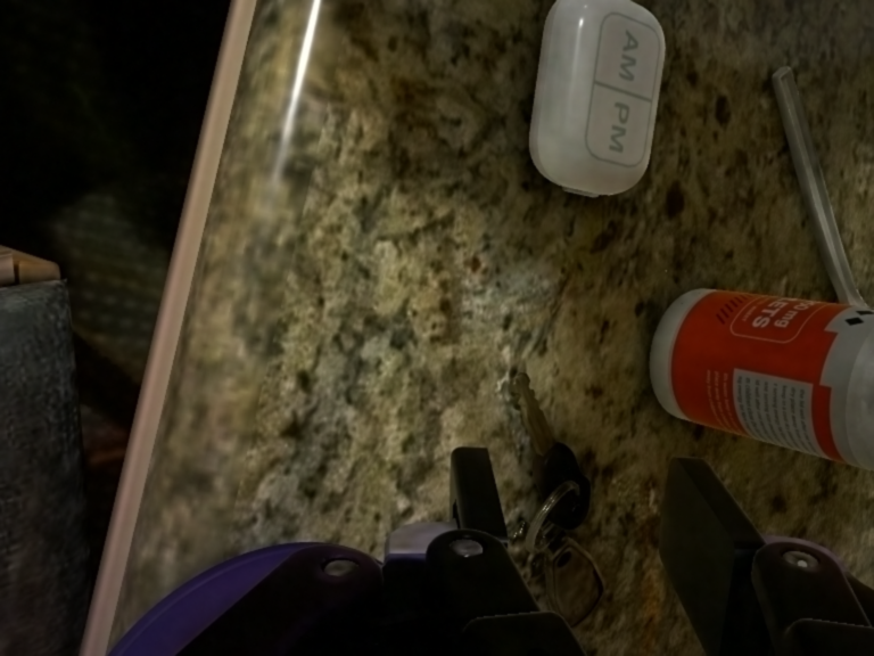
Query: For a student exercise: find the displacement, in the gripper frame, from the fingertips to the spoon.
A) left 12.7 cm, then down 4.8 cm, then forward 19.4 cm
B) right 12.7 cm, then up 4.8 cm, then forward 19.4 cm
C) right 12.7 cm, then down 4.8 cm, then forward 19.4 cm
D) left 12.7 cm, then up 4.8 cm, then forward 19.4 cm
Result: B
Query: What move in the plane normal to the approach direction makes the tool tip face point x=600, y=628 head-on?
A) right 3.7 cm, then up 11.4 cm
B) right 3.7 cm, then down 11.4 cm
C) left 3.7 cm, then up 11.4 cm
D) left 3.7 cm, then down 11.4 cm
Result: B
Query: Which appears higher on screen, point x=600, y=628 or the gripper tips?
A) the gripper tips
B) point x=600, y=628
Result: A
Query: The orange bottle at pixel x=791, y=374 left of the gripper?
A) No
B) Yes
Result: A
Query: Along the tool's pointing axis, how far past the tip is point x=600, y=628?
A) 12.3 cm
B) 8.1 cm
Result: A
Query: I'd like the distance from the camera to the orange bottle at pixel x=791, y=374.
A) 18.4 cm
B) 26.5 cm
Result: B
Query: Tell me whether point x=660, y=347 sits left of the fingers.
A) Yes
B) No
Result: B
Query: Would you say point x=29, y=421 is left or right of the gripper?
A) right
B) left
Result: B
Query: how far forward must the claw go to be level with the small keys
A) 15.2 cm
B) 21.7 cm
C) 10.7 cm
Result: C
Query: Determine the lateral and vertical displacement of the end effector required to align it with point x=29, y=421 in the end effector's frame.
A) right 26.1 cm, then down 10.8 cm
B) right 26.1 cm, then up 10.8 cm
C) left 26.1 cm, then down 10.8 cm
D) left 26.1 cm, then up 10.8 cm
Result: C
